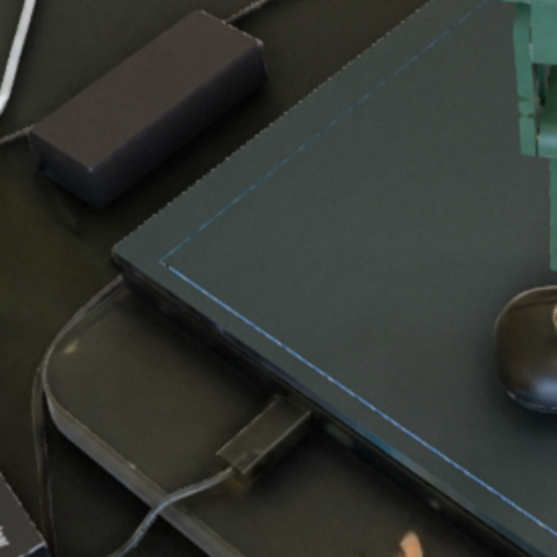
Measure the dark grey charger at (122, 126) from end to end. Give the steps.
Actual span ≈ 11.0 cm
Edges: (52, 179), (245, 34)
Span in pixels = √((245 - 52)² + (179 - 34)²) = 241 px
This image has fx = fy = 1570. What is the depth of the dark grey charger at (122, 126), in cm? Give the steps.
Distance from the camera = focal length × actual span / span in pixels = 1570 × 11.0 / 241 = 71.7 cm
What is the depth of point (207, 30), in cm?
72.0
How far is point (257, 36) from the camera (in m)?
0.752
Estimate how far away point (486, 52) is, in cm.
65.5
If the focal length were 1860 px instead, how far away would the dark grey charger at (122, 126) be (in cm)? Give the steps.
Distance from the camera = focal length × actual span / span in pixels = 1860 × 11.0 / 241 = 84.9 cm
